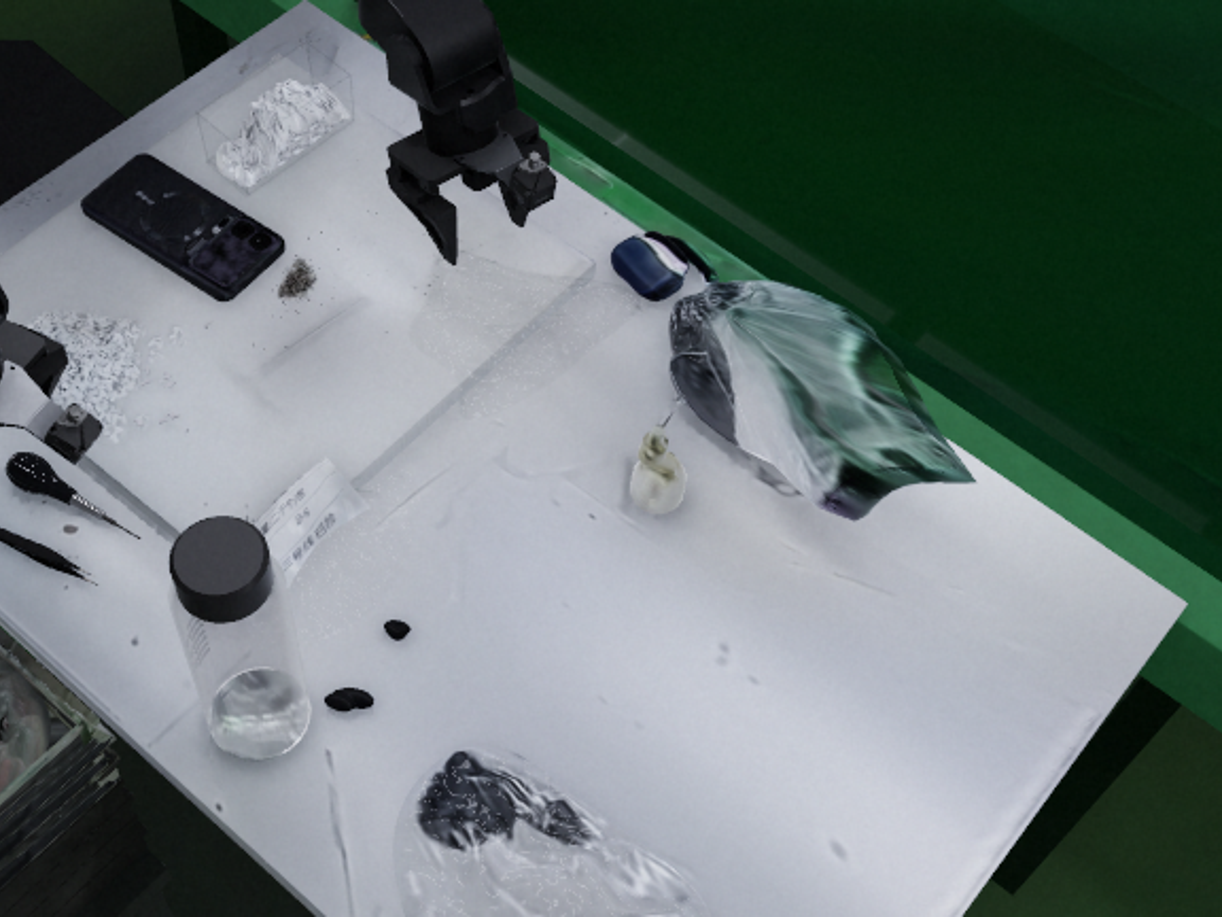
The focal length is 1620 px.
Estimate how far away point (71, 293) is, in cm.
131.1
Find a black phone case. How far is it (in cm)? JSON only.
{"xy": [219, 257], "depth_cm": 132.6}
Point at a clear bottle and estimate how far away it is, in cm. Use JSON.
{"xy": [257, 688], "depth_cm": 102.8}
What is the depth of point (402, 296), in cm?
133.3
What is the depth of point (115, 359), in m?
1.27
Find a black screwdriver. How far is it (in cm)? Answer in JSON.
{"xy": [39, 472], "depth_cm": 121.4}
